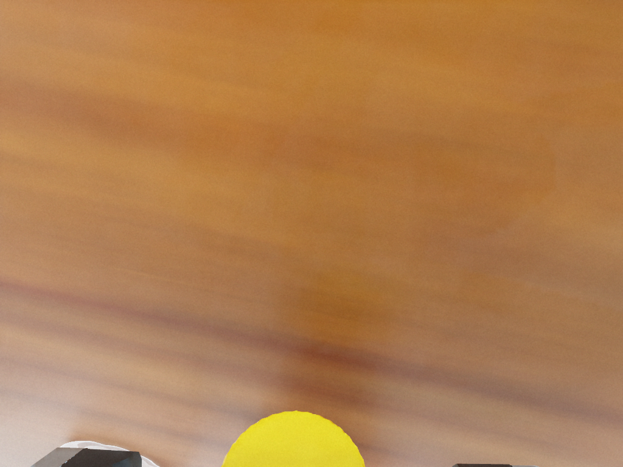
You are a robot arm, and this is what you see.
At what distance from the camera does the surface at <243, 464> appear, in inches?

3.3

Where along the depth axis is the surface at <299, 439>, counting from the camera, in inches?

3.5

In this picture, how far from the camera is the surface at <113, 462>, in inches?

2.8

Depth of the surface at <78, 462> from the viewer, in inches?

2.8

Along the viewing direction, how far away is the surface at <337, 441>, in inches?

3.5

For this image, determine the depth of the surface at <271, 444>. Give it in inches.

3.5

what depth is the surface at <258, 464> at
Give it in inches.

3.3

